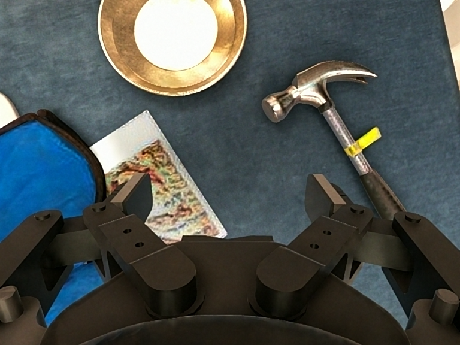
What horizontal-and-vertical displacement aligns the gripper with the hammer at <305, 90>?
(a) 6.8 cm right; 4.2 cm up
(b) 6.8 cm left; 4.2 cm up
(c) 6.8 cm left; 4.2 cm down
(d) 6.8 cm right; 4.2 cm down
Answer:
(a) 6.8 cm right; 4.2 cm up
Determine if the end effector, advanced 30 cm along its pointing direction, would still be short of the hammer.
(a) Yes
(b) No
Answer:
(b) No
How much distance separates the camera from pixel <410, 168>?
(a) 18.0 cm
(b) 27.0 cm
Answer:
(b) 27.0 cm
